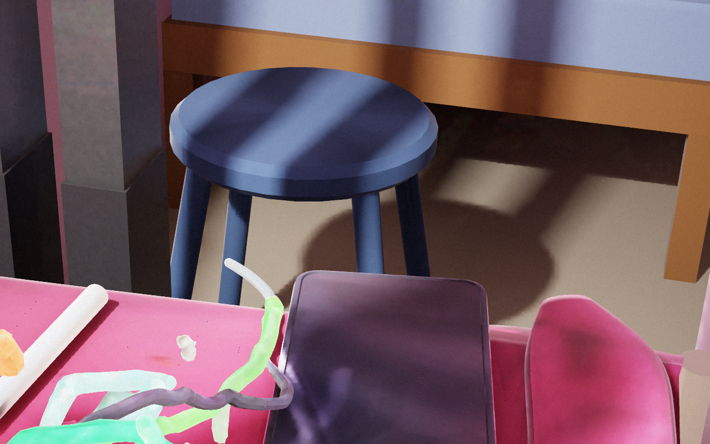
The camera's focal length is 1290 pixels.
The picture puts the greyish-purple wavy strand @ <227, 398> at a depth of 38.7 cm.
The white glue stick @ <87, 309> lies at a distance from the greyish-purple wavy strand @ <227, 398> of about 13.4 cm.
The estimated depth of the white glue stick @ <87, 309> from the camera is 50.2 cm.
